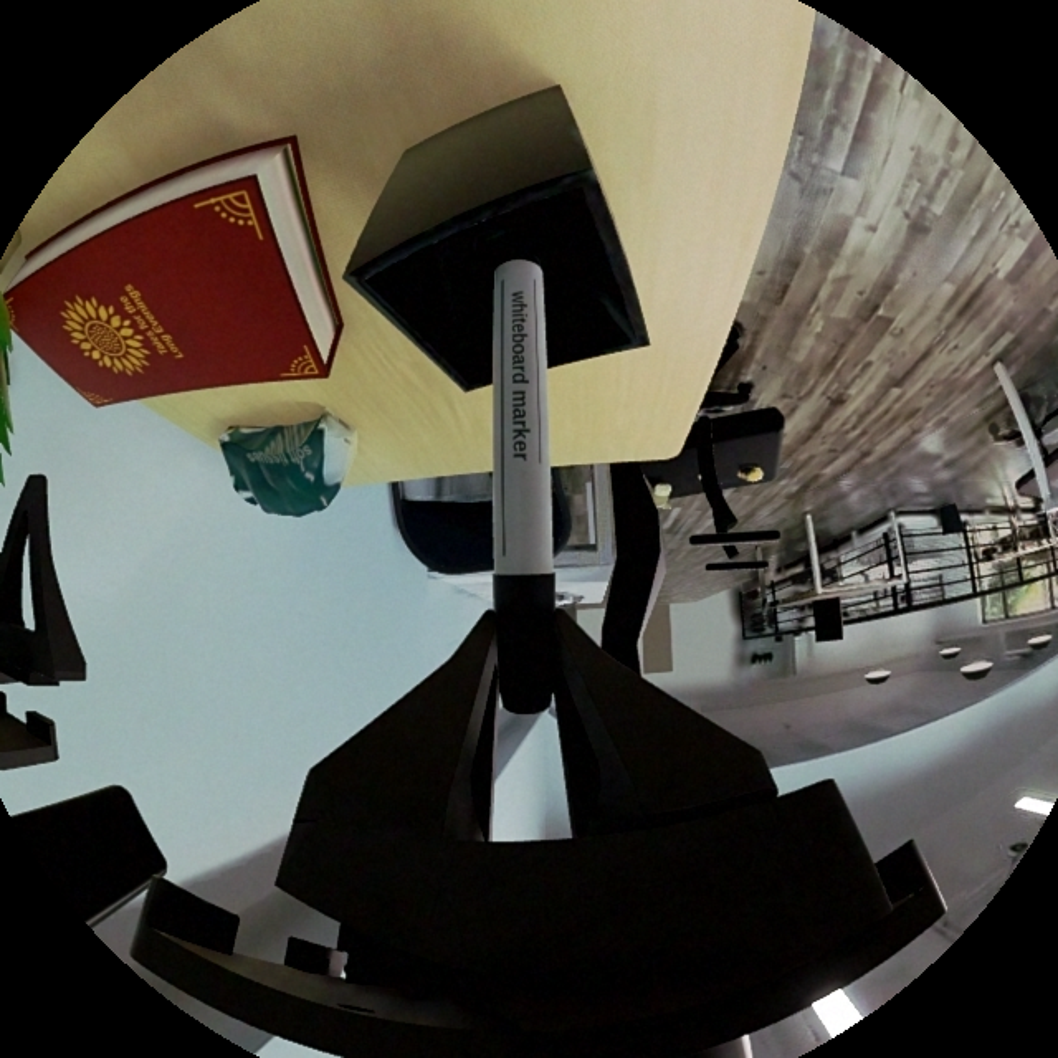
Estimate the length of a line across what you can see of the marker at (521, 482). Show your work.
Real span ~ 1.6 cm
Endpoints: (492, 482), (550, 482)
Span in pixels = 550 - 492 = 58 px
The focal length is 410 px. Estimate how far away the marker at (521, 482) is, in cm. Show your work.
Distance = focal length * real span / span in pixels = 410 * 1.6 / 58 = 11.3 cm
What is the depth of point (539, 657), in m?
0.103
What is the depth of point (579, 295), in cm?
17.0
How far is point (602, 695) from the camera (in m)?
0.063
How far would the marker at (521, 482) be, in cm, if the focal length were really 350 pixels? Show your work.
Distance = focal length * real span / span in pixels = 350 * 1.6 / 58 = 9.7 cm
